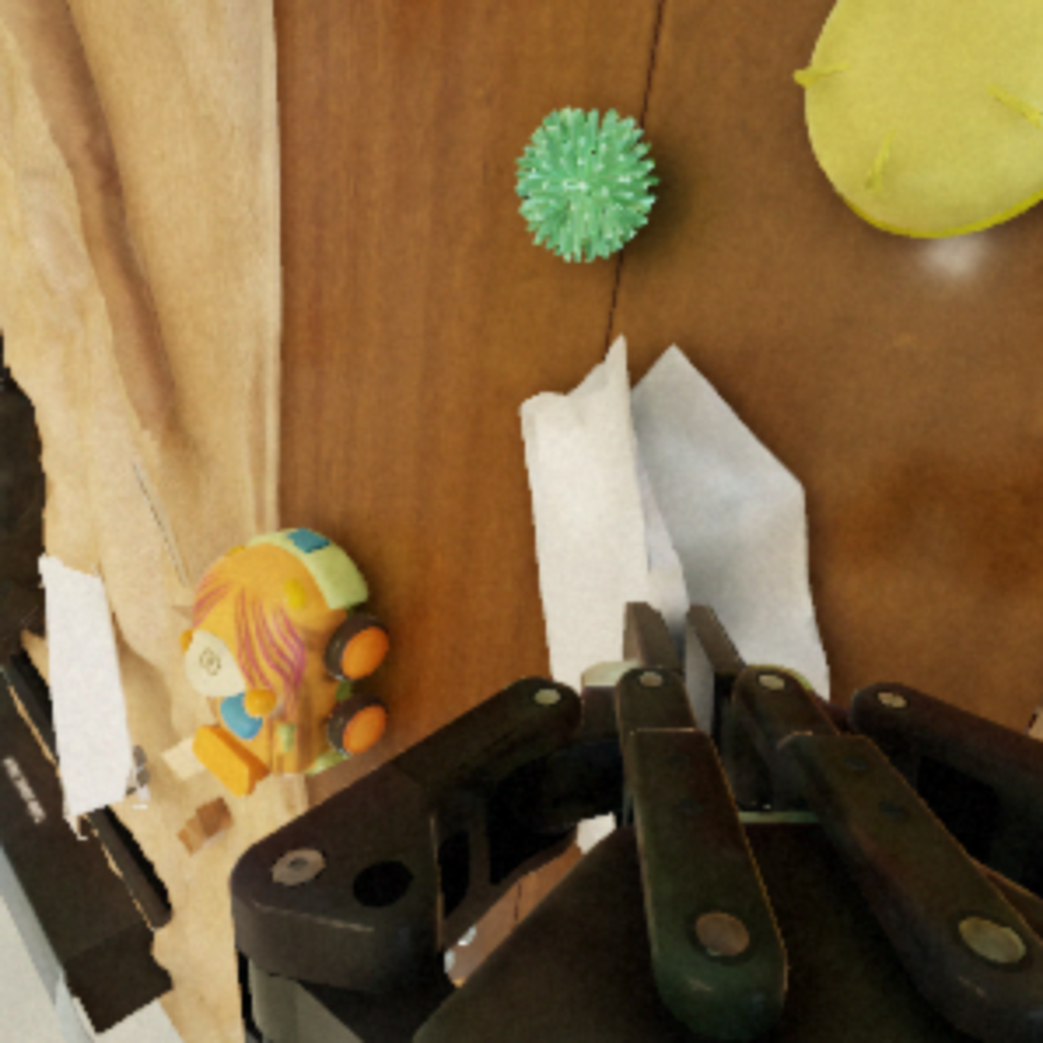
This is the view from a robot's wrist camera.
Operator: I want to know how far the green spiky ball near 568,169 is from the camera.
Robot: The camera is 17.9 centimeters from the green spiky ball near 568,169.
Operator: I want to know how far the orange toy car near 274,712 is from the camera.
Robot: The camera is 31.6 centimeters from the orange toy car near 274,712.
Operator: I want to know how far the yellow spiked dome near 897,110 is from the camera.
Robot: The camera is 13.1 centimeters from the yellow spiked dome near 897,110.
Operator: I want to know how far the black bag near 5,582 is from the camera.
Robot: The camera is 58.2 centimeters from the black bag near 5,582.
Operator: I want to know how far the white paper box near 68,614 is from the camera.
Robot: The camera is 47.8 centimeters from the white paper box near 68,614.
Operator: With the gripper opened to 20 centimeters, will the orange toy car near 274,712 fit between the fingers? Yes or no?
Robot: Yes.
